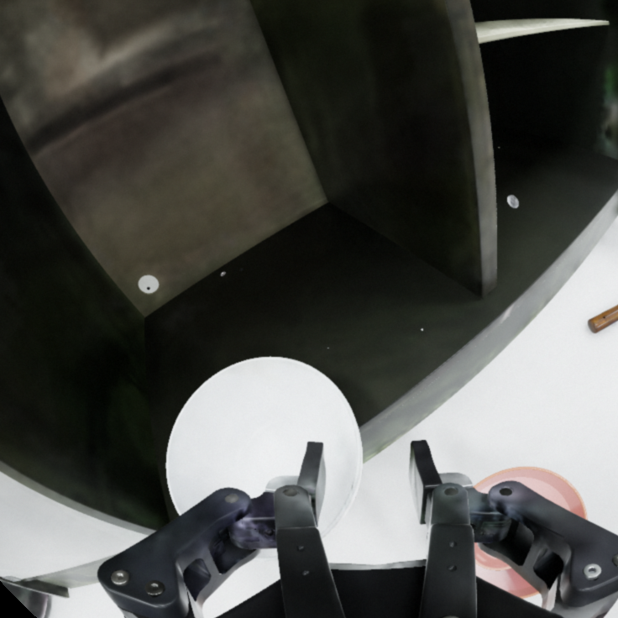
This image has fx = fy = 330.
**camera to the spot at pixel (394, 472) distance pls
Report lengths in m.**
The z-distance from the camera to the spot at pixel (394, 472) is 0.242 meters.

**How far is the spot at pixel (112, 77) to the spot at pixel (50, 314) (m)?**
The vector from the spot at pixel (112, 77) to the spot at pixel (50, 314) has a length of 0.227 meters.

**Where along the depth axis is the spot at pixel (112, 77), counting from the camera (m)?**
Relative to the camera, the spot at pixel (112, 77) sits at a depth of 0.227 meters.

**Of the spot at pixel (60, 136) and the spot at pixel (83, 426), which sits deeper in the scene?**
Out of the spot at pixel (60, 136) and the spot at pixel (83, 426), the one further from the camera is the spot at pixel (60, 136).

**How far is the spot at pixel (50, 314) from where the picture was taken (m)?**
The distance from the camera to the spot at pixel (50, 314) comes out to 0.202 meters.

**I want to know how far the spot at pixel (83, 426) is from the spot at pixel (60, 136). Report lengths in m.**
The Euclidean distance from the spot at pixel (83, 426) to the spot at pixel (60, 136) measures 0.272 meters.

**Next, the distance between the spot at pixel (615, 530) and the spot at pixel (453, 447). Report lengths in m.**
The Euclidean distance from the spot at pixel (615, 530) to the spot at pixel (453, 447) measures 0.156 meters.

